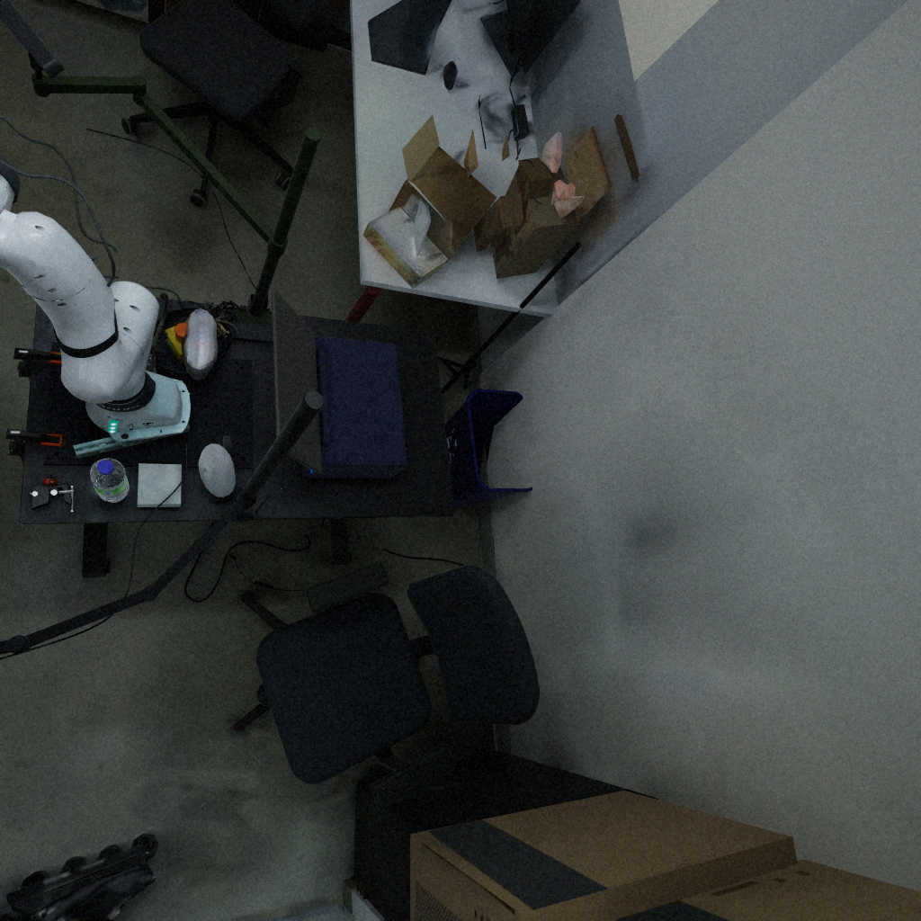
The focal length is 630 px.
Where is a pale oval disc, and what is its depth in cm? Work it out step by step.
Pixel: (219, 474)
Endpoints: (213, 443), (220, 497)
Size in the image = sqrt((220 - 213)^2 + (497 - 443)^2) = 54 px
Actual size ≈ 13.2 cm
Distance from the camera = focal length * actual size / size in the image = 630 * 13.2 / 54 = 154.0 cm
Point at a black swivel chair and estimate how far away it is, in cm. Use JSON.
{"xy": [348, 651], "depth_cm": 195.8}
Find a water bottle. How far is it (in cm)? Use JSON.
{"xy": [103, 470], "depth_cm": 131.7}
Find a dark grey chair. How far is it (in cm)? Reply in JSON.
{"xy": [244, 58], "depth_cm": 243.3}
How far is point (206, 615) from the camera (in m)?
2.246
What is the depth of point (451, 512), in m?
1.849
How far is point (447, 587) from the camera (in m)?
1.762
